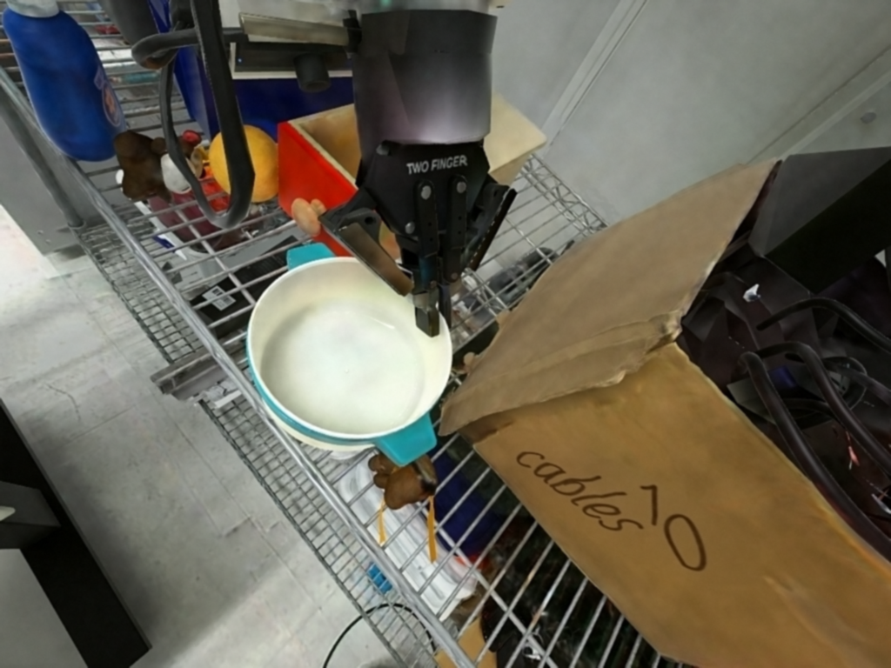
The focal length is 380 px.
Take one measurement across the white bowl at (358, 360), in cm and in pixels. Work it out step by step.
Real size ~ 12.5 cm
Opposite edges: (255, 306), (429, 410)
Apparent size = sqrt((429 - 255)**2 + (410 - 306)**2) = 203 px
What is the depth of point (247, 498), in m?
0.874
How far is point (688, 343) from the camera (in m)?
0.248
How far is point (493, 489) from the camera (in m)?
0.693
